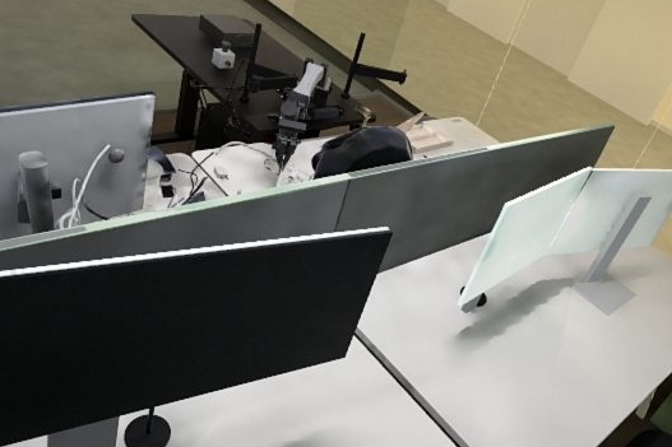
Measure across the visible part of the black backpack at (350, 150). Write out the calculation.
Real span: about 28.7 cm
Endpoints: (312, 158), (409, 139)
Span in pixels = sqrt((409 - 312)^2 + (158 - 139)^2) = 99 px
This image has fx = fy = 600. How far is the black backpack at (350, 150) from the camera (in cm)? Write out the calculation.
Depth = focal length * real span / span in pixels = 600 * 28.7 / 99 = 173.9 cm
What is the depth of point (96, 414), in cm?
99.0
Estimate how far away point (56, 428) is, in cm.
96.1
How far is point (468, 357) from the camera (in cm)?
172.4
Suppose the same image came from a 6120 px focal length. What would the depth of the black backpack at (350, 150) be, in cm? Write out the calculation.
Depth = focal length * real span / span in pixels = 6120 * 28.7 / 99 = 1774.2 cm
